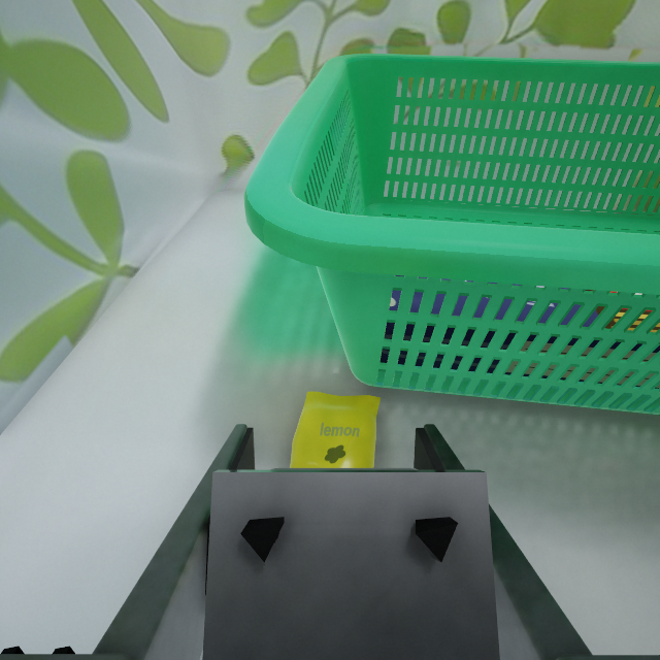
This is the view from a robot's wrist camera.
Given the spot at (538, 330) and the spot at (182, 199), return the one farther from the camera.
The spot at (182, 199)

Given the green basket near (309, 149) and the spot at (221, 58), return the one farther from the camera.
The spot at (221, 58)

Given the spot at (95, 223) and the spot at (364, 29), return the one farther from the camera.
The spot at (364, 29)

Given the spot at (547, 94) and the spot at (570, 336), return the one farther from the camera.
The spot at (547, 94)

